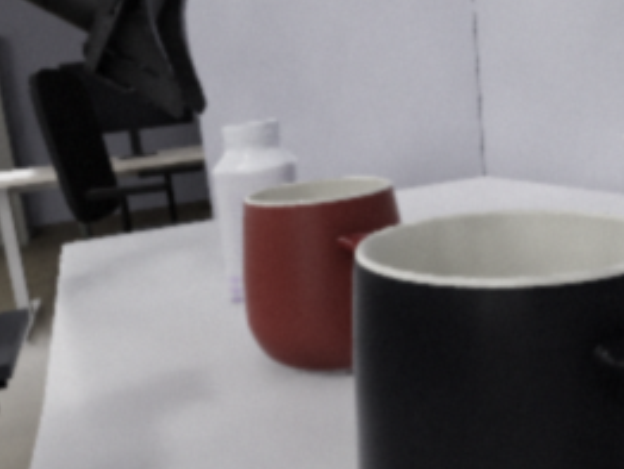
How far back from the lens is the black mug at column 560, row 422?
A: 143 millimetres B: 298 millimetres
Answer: A
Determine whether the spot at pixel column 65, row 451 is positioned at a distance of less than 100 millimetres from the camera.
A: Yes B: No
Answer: B
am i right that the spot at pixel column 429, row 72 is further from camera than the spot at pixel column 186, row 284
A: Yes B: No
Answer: A
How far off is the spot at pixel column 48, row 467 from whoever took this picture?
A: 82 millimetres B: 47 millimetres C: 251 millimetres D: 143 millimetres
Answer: C
